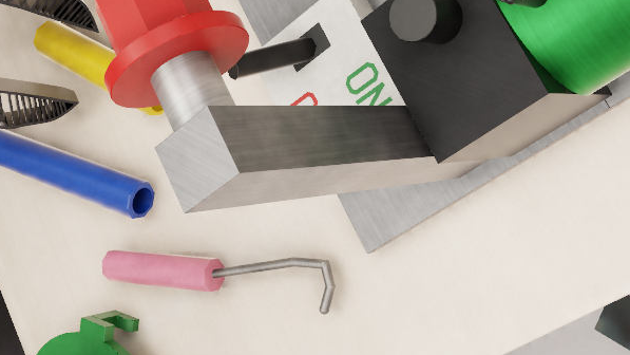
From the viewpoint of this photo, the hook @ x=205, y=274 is 0.547 metres away.
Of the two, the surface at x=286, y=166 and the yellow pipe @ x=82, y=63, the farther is the yellow pipe @ x=82, y=63.
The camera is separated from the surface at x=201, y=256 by 0.572 metres.
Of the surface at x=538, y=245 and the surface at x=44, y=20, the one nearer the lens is the surface at x=538, y=245.
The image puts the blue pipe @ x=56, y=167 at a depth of 0.603 metres.
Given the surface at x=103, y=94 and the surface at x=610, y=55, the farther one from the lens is the surface at x=103, y=94.
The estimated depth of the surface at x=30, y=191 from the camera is 0.651 metres.
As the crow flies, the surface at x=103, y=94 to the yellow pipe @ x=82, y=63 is 0.029 metres.
